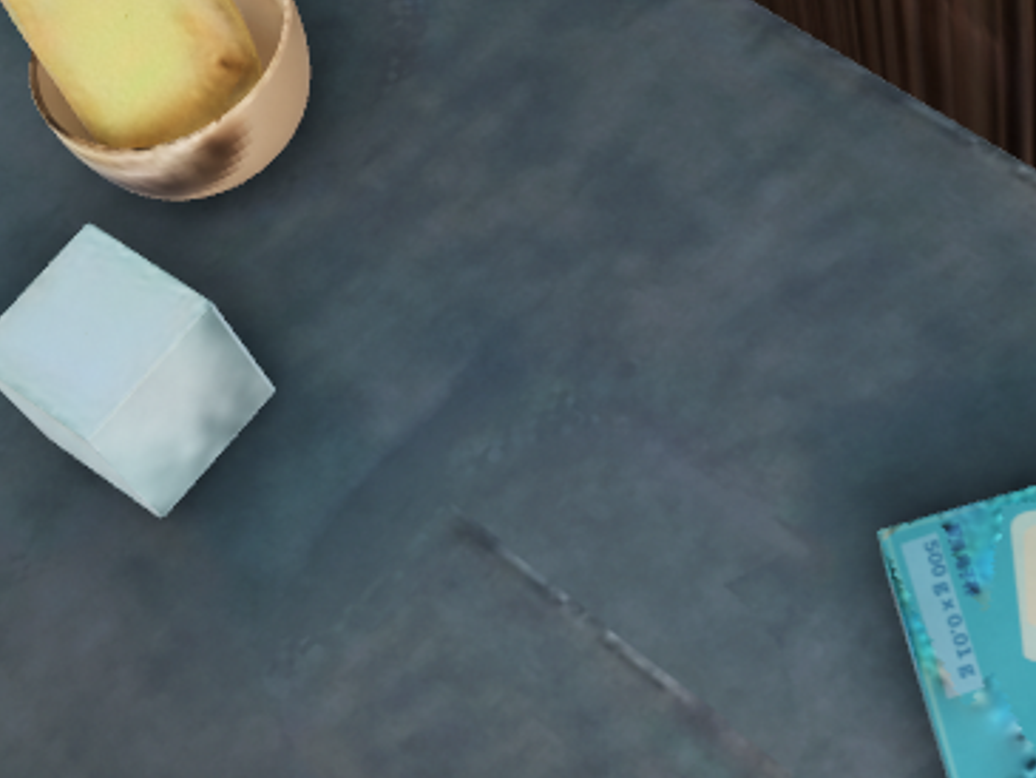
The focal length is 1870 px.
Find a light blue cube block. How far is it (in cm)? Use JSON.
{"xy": [86, 353], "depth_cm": 70.7}
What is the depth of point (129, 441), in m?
0.710
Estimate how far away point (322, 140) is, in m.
0.814
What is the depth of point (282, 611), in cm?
72.6
